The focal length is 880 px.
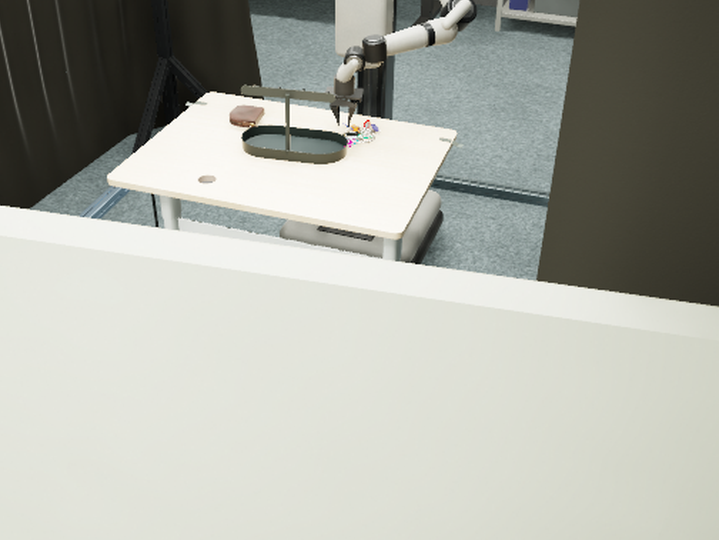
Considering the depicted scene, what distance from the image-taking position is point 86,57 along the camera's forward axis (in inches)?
143.80

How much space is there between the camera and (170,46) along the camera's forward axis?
3744 millimetres

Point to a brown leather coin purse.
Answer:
(250, 112)

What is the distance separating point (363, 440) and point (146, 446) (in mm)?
268

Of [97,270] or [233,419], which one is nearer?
[97,270]

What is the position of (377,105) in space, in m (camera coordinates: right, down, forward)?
(0.060, -0.555, 2.942)

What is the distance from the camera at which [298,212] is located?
214.6cm

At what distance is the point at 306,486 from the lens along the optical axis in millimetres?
1005

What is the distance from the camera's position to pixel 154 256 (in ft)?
2.85

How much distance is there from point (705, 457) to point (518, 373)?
0.20m

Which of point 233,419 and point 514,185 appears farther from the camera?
point 514,185

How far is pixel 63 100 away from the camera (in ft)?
11.73

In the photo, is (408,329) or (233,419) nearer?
(408,329)

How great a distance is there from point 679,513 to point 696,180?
1.122ft

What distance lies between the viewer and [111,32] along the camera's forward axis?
373.6 centimetres

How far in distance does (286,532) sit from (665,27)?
0.70 metres

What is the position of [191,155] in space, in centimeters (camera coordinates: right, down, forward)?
(-45.5, -31.2, 238.5)

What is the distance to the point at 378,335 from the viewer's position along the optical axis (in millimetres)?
856

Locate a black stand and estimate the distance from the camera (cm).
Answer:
(283, 147), 242.3 cm
